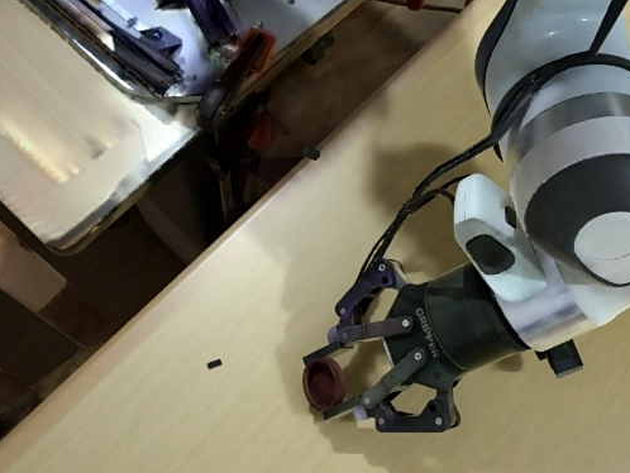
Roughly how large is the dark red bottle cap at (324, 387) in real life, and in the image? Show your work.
Actual span: about 4.2 cm
Opposite edges: (324, 357), (324, 410)
Span in pixels = 410 - 357 = 53 px
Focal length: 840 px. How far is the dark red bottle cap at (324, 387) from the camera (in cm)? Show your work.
Depth = focal length * actual span / span in pixels = 840 * 4.2 / 53 = 66.6 cm
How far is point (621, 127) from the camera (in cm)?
45.5
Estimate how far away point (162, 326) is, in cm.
70.0
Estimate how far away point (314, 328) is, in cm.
71.3
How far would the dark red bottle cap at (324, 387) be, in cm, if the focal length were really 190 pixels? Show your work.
Depth = focal length * actual span / span in pixels = 190 * 4.2 / 53 = 15.1 cm
